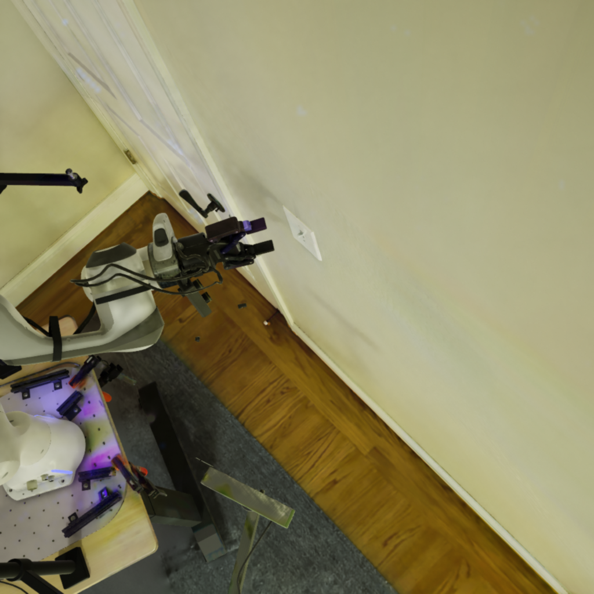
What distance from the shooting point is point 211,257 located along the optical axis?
1.21 m

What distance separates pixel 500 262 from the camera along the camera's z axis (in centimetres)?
66.6

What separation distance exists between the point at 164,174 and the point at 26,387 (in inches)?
35.16

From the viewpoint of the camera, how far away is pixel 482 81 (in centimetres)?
46.8

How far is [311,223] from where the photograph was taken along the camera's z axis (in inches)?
45.27

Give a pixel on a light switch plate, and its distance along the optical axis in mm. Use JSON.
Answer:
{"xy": [294, 222], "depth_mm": 1227}

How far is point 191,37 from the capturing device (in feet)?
2.99

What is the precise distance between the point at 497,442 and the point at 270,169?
2.226 ft

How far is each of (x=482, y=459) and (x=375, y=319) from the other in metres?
0.48

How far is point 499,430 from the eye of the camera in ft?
3.94

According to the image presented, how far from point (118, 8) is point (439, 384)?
890 mm

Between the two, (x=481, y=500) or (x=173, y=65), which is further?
(x=481, y=500)

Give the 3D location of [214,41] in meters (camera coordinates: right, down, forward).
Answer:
(-0.105, -0.326, 0.846)

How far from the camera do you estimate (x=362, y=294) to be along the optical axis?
4.090 feet

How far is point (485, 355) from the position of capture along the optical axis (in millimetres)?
939

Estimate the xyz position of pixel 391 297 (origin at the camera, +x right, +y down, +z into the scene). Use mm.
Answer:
(157, 0, 1105)

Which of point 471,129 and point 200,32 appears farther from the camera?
point 200,32

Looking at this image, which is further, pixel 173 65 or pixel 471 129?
pixel 173 65
